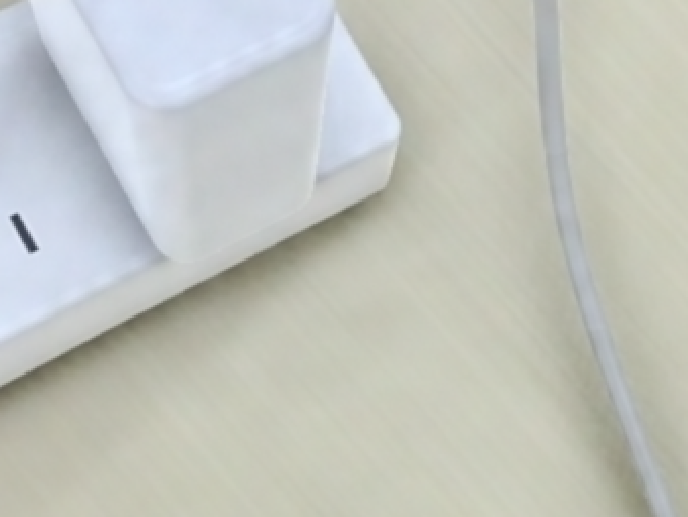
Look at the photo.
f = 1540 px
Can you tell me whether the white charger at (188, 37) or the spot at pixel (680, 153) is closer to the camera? The nearer one is the white charger at (188, 37).
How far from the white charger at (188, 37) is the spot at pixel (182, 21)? Just about 2 mm.
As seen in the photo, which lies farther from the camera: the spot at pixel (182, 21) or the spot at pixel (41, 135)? The spot at pixel (41, 135).
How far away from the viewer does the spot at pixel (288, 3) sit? It's 188 mm away.
